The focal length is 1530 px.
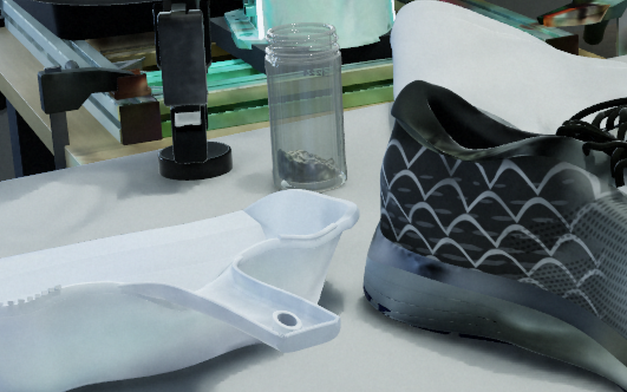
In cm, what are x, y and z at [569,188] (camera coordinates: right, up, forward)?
(11.2, 0.3, 67.0)

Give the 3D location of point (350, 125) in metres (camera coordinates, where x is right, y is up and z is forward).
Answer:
(0.027, 0.051, 1.110)

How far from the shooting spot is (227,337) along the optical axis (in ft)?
2.35

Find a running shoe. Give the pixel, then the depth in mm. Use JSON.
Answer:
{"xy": [454, 234], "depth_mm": 717}

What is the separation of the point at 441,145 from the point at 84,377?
0.20 m

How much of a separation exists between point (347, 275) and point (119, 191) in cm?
22.4

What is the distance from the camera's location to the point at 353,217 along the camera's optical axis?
75.8 cm

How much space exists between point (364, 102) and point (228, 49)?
18.4cm

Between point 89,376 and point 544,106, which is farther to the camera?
point 544,106

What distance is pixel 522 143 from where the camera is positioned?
0.68 meters

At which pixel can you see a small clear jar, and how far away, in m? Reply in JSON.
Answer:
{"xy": [317, 130], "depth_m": 0.950}

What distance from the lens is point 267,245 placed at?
2.298 ft

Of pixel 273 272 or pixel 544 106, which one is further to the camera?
pixel 544 106

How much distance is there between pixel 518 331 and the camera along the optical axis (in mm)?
703

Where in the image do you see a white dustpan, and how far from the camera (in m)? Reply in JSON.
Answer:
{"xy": [178, 305], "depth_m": 0.651}

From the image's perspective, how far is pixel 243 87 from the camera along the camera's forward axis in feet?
4.99

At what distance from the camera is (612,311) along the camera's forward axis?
0.67 metres

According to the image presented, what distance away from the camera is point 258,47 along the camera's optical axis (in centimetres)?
157.0

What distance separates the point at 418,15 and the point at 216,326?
558 millimetres

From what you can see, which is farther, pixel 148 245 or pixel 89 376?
pixel 148 245
